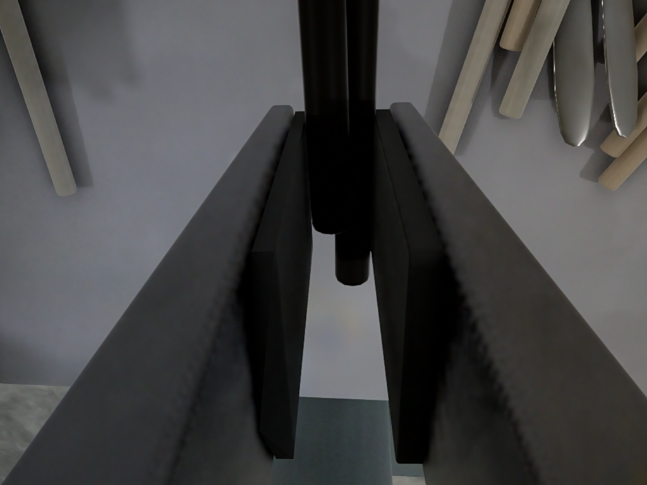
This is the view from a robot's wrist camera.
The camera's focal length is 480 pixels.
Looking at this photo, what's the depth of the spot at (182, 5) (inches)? Approximately 6.1in
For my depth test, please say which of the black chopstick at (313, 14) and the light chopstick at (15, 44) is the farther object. The light chopstick
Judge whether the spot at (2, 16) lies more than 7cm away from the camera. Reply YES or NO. YES
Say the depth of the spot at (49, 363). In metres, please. Approximately 0.237m
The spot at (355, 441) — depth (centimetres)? Approximately 58.1cm
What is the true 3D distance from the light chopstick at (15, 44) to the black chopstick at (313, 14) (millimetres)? Approximately 132mm
